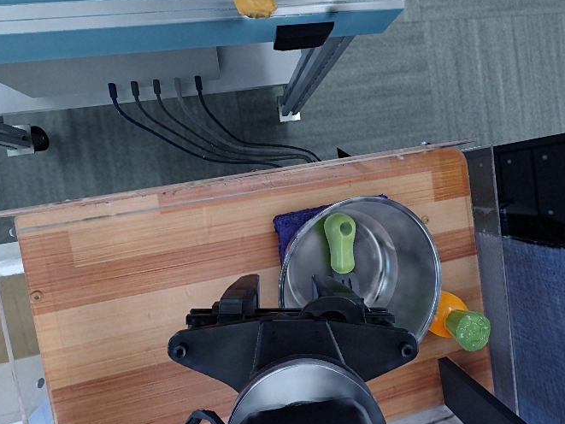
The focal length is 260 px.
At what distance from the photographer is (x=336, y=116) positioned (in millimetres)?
768

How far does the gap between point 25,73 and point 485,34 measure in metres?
1.212

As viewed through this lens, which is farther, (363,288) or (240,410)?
(363,288)

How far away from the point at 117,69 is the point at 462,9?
1.033 metres

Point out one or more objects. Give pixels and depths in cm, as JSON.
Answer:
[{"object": "spatula", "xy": [343, 240], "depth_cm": 19.7}]

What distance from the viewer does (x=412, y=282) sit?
0.206 metres

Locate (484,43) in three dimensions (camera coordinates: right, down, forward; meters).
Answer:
(0.662, -0.556, 0.838)

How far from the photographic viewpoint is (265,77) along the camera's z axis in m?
0.538

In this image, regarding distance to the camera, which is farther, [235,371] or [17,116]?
[17,116]

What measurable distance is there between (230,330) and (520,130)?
1181 mm

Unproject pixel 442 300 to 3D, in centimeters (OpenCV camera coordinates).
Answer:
(14.3, 7.8, 23.9)

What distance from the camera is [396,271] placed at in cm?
22.1

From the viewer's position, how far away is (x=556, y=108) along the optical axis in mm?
902

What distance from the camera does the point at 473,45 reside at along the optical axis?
2.729 feet

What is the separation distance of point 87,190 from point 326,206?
70.4cm

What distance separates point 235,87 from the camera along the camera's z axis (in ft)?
1.737

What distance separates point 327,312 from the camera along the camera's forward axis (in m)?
0.130

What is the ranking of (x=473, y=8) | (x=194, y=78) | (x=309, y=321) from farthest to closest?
(x=473, y=8), (x=194, y=78), (x=309, y=321)
